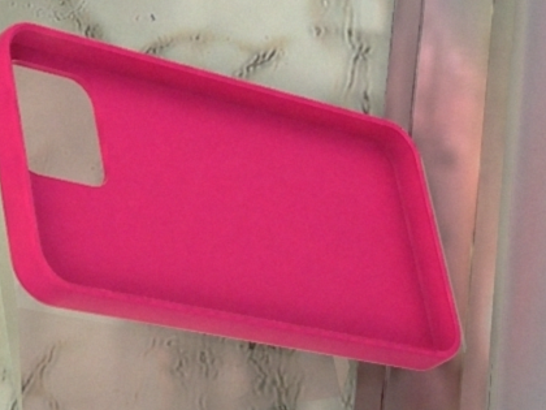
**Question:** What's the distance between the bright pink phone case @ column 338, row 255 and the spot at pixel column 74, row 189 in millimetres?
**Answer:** 92 millimeters

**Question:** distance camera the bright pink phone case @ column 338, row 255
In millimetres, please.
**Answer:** 651 millimeters

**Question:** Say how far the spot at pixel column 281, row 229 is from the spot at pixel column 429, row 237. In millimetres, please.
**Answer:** 53 millimeters

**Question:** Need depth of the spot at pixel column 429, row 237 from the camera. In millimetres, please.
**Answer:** 672 millimeters

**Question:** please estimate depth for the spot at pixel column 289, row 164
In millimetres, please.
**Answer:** 653 millimeters

